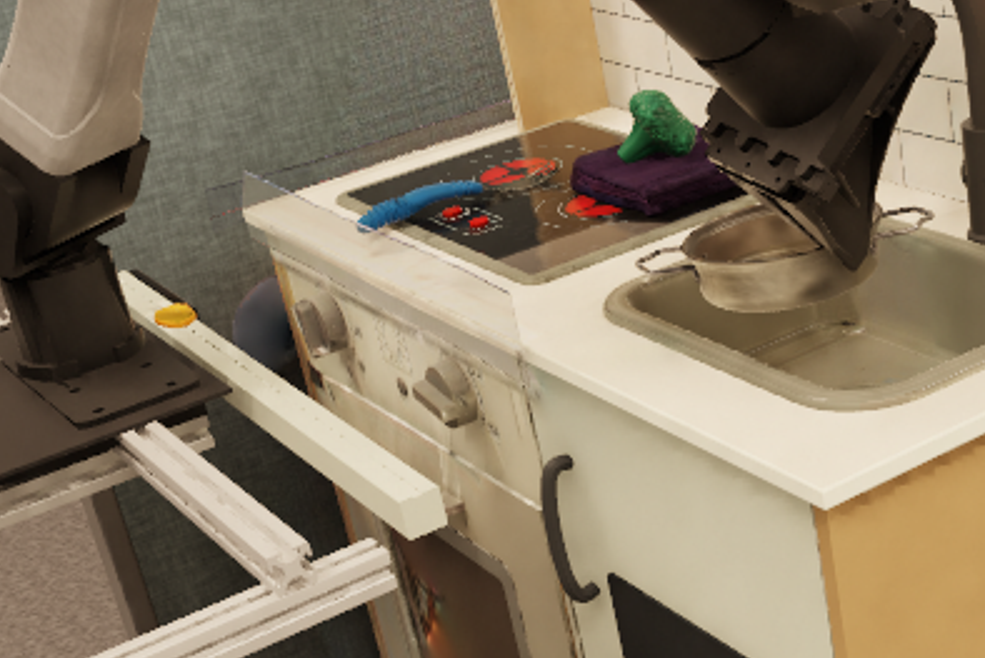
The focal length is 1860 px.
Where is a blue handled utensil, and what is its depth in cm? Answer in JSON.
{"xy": [388, 213], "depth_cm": 118.6}
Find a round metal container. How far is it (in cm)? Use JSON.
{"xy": [761, 273], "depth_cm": 87.7}
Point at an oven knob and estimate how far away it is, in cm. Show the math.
Location: (331, 339)
Opposite edges: (310, 296), (334, 352)
Span in the image = √((334 − 310)² + (352 − 296)²) = 61 px
Actual span ≈ 4.0 cm
Depth = focal length × actual span ÷ span in the image = 1860 × 4.0 ÷ 61 = 122.0 cm
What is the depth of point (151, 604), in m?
1.426
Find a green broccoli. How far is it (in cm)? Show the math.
Location: (678, 136)
Opposite edges: (650, 90), (658, 152)
Span in the image = √((658 − 650)² + (152 − 90)²) = 63 px
Actual span ≈ 3.9 cm
Depth = focal length × actual span ÷ span in the image = 1860 × 3.9 ÷ 63 = 115.1 cm
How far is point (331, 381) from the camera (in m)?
1.295
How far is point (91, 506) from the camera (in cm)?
138.6
